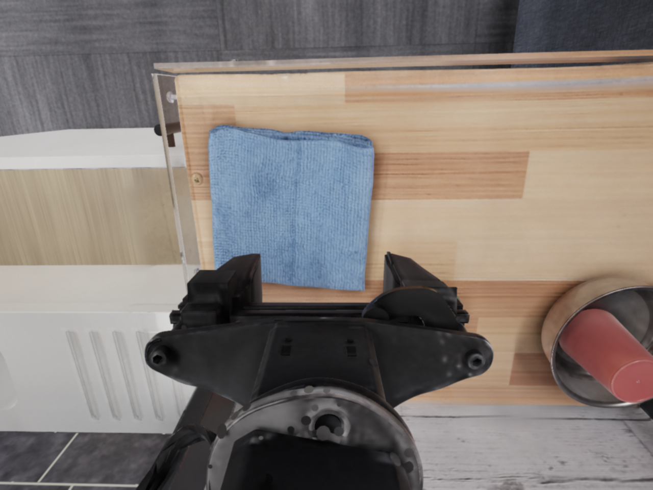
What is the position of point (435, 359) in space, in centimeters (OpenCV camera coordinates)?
(3.2, 3.3, 11.4)

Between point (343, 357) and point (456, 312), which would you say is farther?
point (456, 312)

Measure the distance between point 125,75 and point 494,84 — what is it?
0.807 meters

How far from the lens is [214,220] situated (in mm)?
265

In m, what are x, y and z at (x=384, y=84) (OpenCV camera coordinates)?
(0.036, -0.097, 0.239)

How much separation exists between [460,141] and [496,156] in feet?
0.084

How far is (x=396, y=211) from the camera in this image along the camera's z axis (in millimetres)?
266

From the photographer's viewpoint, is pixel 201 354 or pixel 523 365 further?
pixel 523 365

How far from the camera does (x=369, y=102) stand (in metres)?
0.243

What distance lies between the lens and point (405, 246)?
0.901 ft

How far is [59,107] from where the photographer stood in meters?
0.833

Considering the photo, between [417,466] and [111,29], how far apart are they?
3.132 ft

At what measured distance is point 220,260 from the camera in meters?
0.275

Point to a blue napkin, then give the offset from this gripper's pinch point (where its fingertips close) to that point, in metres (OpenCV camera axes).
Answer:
(287, 207), offset (-0.024, -0.038, 0.082)

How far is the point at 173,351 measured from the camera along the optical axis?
11.3 cm

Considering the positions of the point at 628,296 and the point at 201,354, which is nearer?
the point at 201,354

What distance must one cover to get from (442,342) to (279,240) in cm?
17.1

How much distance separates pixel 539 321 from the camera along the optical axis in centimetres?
29.1

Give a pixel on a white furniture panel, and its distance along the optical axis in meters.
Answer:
(54, 155), 0.388 meters
